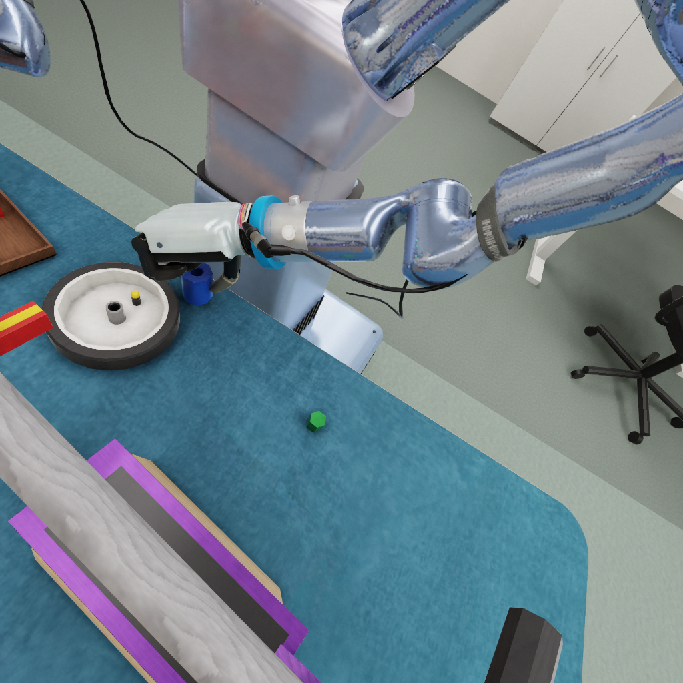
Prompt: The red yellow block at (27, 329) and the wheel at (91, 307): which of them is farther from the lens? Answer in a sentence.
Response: Of the red yellow block at (27, 329) and the wheel at (91, 307), the one sitting further away is the wheel.

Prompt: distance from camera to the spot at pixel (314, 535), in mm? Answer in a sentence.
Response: The distance from the camera to the spot at pixel (314, 535) is 420 millimetres.

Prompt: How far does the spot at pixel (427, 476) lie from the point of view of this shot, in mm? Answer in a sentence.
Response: Along the camera's viewing axis, the spot at pixel (427, 476) is 499 millimetres out.

